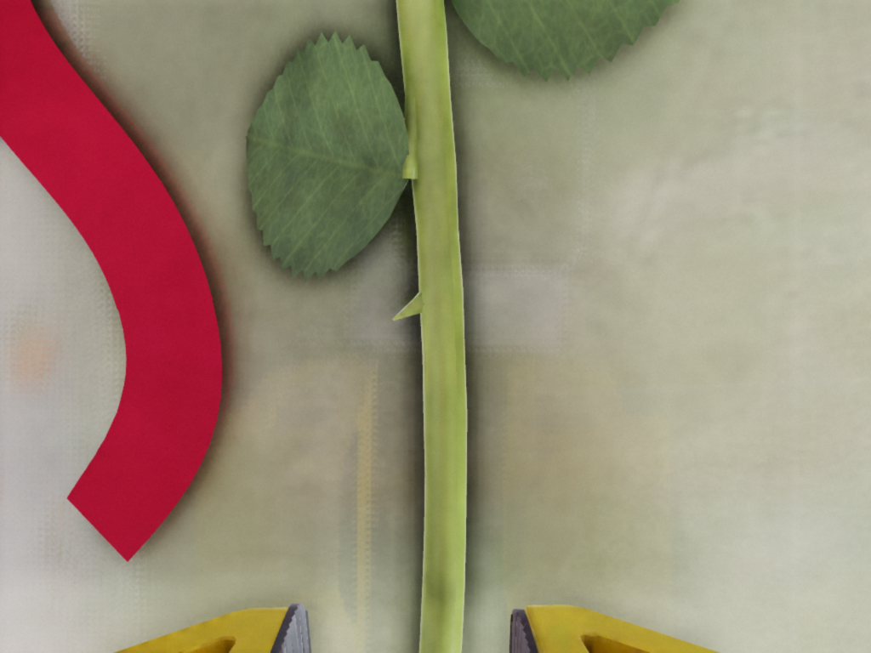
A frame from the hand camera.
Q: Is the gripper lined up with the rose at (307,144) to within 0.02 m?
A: No
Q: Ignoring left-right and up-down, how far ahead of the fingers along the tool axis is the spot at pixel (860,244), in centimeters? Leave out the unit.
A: 2.5
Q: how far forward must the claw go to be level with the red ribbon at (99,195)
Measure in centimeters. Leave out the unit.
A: 2.8
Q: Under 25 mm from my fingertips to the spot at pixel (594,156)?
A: No
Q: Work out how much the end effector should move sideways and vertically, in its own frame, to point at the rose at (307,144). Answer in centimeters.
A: left 1.1, up 4.4
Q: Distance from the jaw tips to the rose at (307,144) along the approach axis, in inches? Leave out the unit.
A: 1.0
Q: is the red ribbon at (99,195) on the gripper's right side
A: No
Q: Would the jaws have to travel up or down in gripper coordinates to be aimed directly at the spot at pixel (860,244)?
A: up
